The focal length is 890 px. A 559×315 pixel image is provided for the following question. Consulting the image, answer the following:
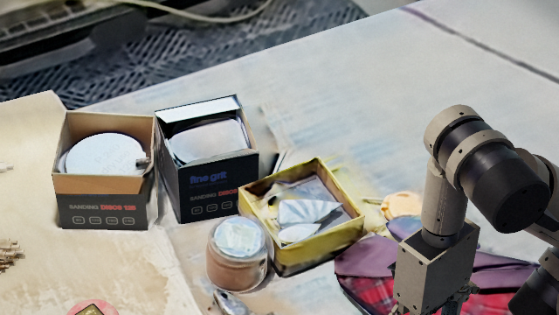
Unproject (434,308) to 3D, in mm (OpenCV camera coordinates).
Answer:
(165, 160, 942)

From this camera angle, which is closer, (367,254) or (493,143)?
(493,143)

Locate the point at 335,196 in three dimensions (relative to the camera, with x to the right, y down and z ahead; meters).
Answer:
(0.084, 0.058, 1.317)

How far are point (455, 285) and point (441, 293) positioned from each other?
0.077 ft

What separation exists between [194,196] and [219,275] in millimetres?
134

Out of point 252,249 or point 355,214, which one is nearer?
point 252,249

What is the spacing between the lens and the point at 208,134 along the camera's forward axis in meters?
1.318

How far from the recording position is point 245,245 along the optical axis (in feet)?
3.939

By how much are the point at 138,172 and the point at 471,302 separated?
498 mm

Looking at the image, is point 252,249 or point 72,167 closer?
point 252,249

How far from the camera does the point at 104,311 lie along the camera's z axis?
108.4cm

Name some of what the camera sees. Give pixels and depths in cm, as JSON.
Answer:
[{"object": "cardboard box", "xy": [116, 194], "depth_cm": 124.6}, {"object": "white folded disc", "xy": [296, 231], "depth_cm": 123.4}, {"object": "brown jar", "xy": [238, 276], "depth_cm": 120.2}]

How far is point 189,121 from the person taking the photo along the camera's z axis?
1353mm

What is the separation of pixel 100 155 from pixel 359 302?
1.408 ft

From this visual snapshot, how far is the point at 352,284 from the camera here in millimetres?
1217

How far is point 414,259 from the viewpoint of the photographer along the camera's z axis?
884mm

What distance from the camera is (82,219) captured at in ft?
4.201

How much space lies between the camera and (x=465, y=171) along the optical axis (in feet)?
2.517
